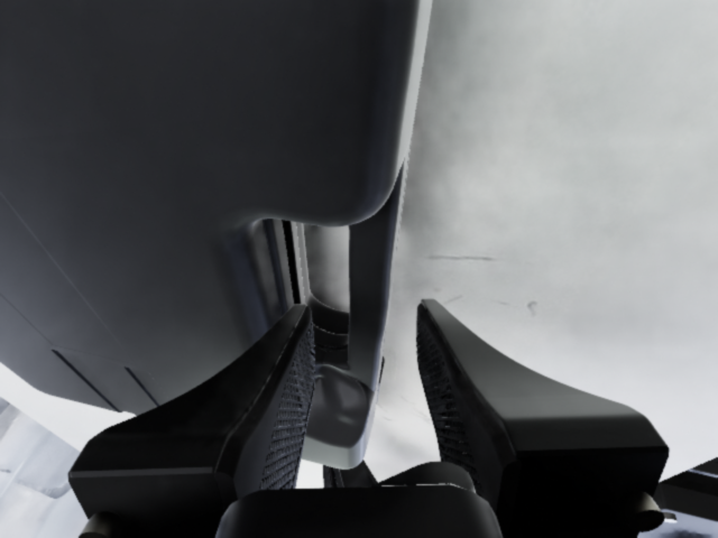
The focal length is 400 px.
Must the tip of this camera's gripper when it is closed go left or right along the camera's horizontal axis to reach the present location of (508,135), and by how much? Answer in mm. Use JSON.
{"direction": "right", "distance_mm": 44}

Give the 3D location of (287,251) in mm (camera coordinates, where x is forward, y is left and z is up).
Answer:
(143, 26, 6)

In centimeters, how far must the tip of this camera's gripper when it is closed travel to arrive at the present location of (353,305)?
1.7

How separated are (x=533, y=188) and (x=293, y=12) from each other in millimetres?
102

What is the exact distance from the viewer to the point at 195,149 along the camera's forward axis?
0.082 m

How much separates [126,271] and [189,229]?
37 mm

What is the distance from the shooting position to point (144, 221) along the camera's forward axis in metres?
0.103

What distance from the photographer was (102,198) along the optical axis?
100mm

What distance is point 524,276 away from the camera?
16.4 centimetres

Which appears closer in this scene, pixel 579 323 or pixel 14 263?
pixel 14 263

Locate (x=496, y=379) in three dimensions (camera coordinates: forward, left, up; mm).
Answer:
(72, -25, -20)

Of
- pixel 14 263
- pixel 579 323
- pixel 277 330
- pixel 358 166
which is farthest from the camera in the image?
pixel 579 323

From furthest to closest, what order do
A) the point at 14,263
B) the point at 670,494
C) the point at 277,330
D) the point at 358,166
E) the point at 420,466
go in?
the point at 670,494, the point at 14,263, the point at 277,330, the point at 358,166, the point at 420,466

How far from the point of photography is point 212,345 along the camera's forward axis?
147mm

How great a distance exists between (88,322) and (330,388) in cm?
10.4

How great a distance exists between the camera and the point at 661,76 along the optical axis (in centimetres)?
10.3

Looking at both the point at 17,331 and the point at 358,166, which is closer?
the point at 358,166

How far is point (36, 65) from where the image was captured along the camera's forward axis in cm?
7.6

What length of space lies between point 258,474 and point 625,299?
0.522 ft

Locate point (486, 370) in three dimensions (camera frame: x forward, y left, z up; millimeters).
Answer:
(76, -24, -19)

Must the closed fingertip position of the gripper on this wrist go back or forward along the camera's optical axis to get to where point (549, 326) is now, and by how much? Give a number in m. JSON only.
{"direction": "forward", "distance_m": 0.060}

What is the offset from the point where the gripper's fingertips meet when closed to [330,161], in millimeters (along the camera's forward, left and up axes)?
(-47, 7, 39)

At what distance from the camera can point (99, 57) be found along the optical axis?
0.072 meters

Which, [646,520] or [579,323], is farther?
[579,323]

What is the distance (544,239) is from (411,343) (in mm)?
97

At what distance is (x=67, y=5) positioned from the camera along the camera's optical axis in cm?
6.6

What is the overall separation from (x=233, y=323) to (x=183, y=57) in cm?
8.4
